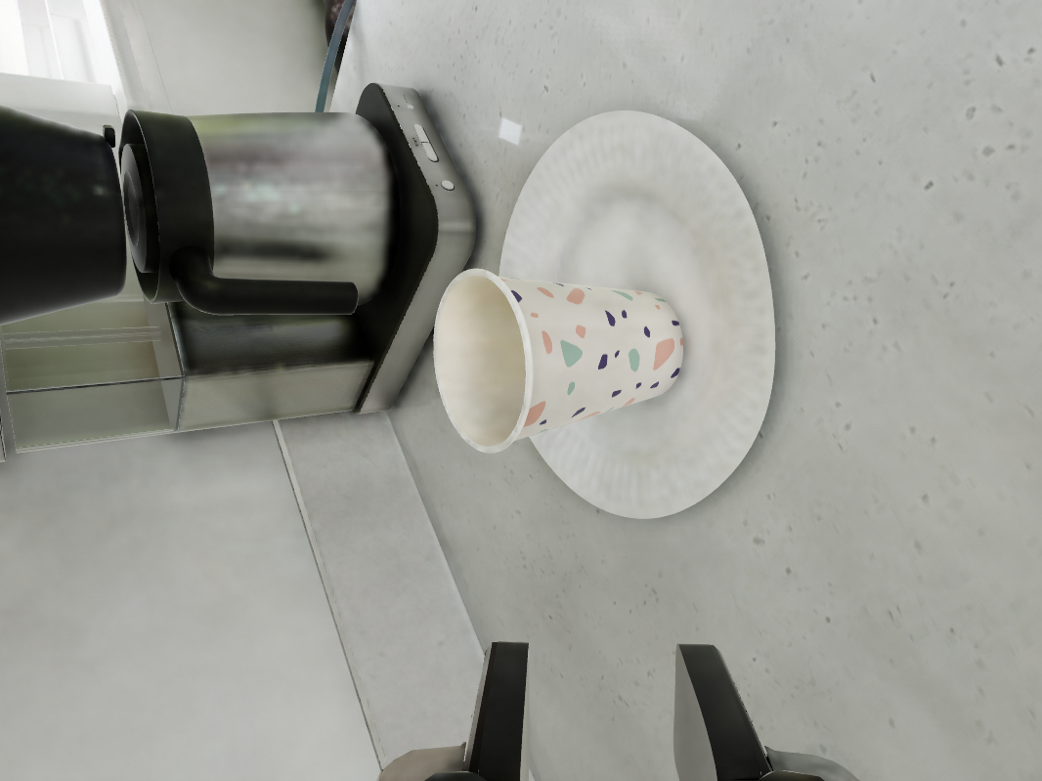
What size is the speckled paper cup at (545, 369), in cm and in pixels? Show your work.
Real span ≈ 12.7 cm
Edge pixels: (434, 354), (670, 386)
Span in pixels = √((670 − 434)² + (386 − 354)²) = 238 px
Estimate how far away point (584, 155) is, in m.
0.421
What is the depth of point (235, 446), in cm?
66.0
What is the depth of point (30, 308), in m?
0.459
